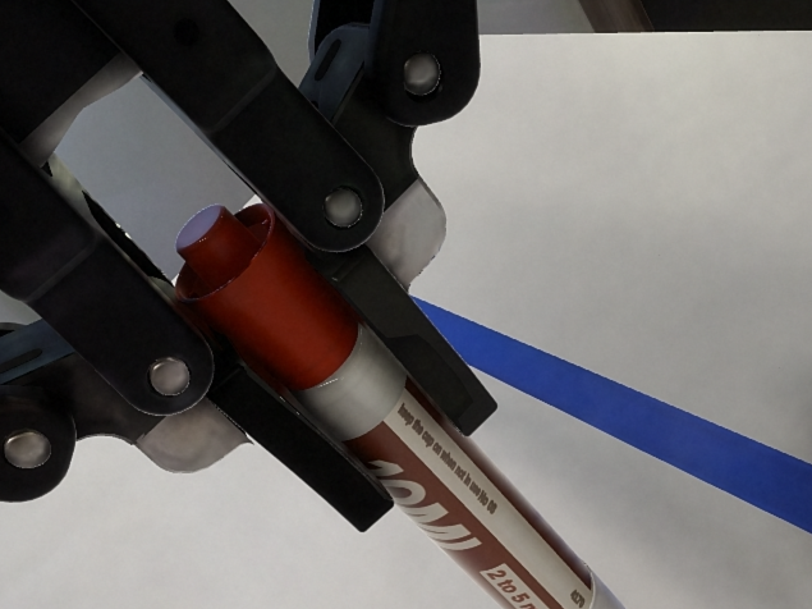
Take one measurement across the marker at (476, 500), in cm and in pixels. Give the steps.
Physical size ~ 1.6 cm
Endpoints: (434, 542), (504, 474)
Apparent size = sqrt((504 - 434)**2 + (542 - 474)**2) = 98 px
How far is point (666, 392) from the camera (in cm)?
37.4
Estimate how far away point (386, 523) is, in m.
0.415
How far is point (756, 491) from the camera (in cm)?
32.2
